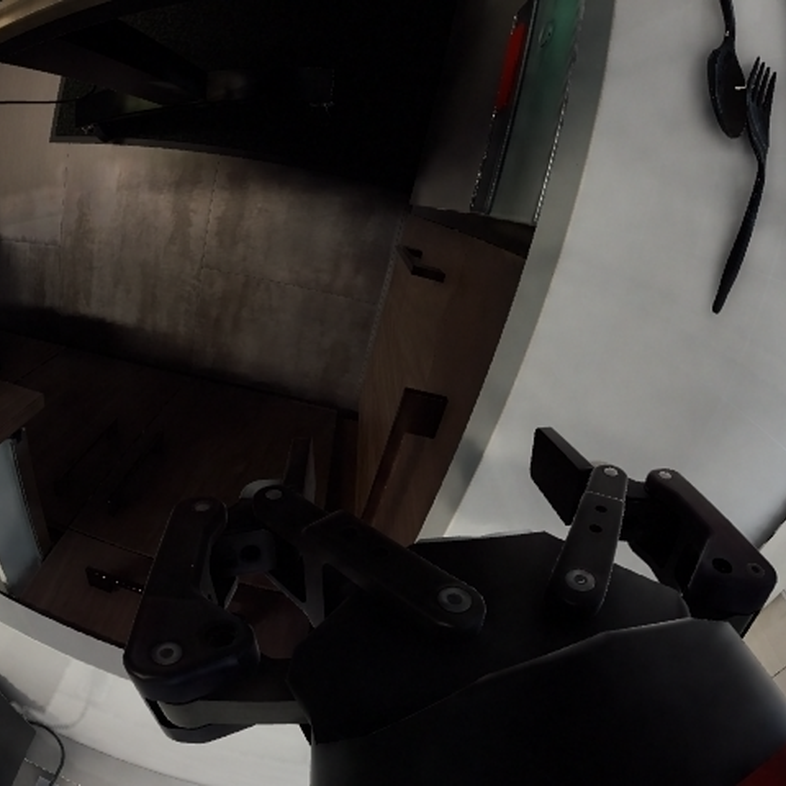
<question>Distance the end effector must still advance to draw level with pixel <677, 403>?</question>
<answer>~0.8 in</answer>
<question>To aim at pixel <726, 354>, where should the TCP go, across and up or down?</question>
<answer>7.4 in to the right; 1.5 in up</answer>
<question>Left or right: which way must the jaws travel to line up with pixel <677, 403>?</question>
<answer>Right</answer>
